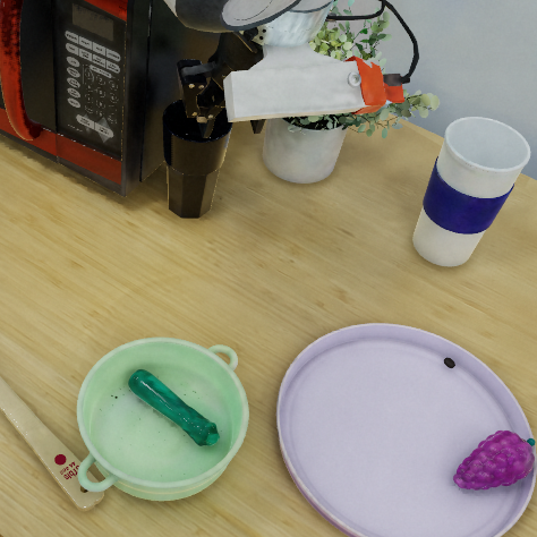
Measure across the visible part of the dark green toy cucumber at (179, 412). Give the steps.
True span ≈ 10.3 cm
Edge pixels: (132, 374), (216, 442)
Span in the image = √((216 - 132)² + (442 - 374)²) = 108 px
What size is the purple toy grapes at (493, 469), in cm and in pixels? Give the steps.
True span ≈ 6.6 cm
Edge pixels: (474, 490), (523, 438)
Span in the image = √((523 - 474)² + (490 - 438)²) = 71 px
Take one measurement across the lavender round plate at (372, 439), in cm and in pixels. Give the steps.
True span ≈ 25.1 cm
Edge pixels: (282, 380), (527, 503)
Span in the image = √((527 - 282)² + (503 - 380)²) = 274 px
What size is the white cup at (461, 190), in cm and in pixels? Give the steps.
True span ≈ 17.3 cm
Edge pixels: (424, 258), (500, 122)
Span in the image = √((500 - 424)² + (258 - 122)²) = 156 px
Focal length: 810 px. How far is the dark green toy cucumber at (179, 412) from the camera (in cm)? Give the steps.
Depth = focal length · true span / span in the image = 810 · 10.3 / 108 = 77.2 cm
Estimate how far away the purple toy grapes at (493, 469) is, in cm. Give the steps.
Depth = focal length · true span / span in the image = 810 · 6.6 / 71 = 75.3 cm
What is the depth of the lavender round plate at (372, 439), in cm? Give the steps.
Depth = focal length · true span / span in the image = 810 · 25.1 / 274 = 74.2 cm
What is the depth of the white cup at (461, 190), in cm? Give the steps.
Depth = focal length · true span / span in the image = 810 · 17.3 / 156 = 89.8 cm
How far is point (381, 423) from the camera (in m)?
0.793
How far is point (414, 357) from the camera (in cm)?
84.7
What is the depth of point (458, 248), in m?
0.911
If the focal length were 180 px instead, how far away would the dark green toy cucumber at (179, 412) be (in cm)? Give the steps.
Depth = focal length · true span / span in the image = 180 · 10.3 / 108 = 17.2 cm
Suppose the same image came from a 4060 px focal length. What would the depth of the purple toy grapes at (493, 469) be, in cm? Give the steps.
Depth = focal length · true span / span in the image = 4060 · 6.6 / 71 = 377.4 cm
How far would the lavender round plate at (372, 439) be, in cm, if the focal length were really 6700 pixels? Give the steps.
Depth = focal length · true span / span in the image = 6700 · 25.1 / 274 = 613.8 cm
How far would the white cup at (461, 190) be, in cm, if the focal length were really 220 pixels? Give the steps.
Depth = focal length · true span / span in the image = 220 · 17.3 / 156 = 24.4 cm
